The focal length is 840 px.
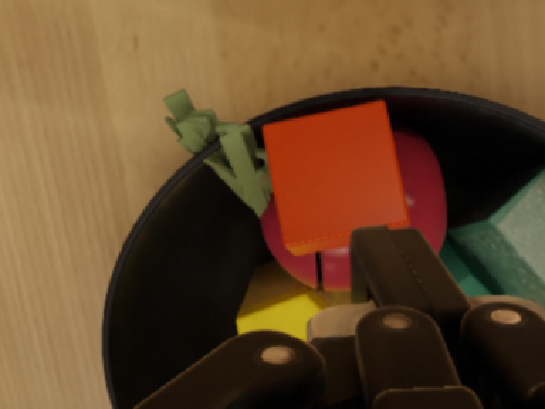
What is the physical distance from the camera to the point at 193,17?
282mm

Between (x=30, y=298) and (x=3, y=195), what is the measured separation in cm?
4.3

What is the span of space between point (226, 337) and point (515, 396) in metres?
0.215

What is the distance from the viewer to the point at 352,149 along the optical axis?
21.5 cm

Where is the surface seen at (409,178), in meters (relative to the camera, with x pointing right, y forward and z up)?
(0.039, 0.243, 0.008)

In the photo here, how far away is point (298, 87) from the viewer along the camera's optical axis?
0.288m

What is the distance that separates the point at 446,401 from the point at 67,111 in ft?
0.753

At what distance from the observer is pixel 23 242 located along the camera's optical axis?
0.316m

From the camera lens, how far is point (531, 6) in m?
0.273

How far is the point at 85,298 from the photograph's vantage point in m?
0.323

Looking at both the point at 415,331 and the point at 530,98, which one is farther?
the point at 530,98

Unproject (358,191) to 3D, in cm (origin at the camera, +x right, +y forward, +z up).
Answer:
(2.2, 21.3, 0.3)

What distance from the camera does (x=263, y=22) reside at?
281mm

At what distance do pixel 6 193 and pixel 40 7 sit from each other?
71 millimetres

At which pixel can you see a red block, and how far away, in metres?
(335, 151), 0.215 metres

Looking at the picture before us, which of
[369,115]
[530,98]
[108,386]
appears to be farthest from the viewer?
[530,98]

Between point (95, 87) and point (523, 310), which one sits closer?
point (523, 310)

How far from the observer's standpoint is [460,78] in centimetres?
28.3
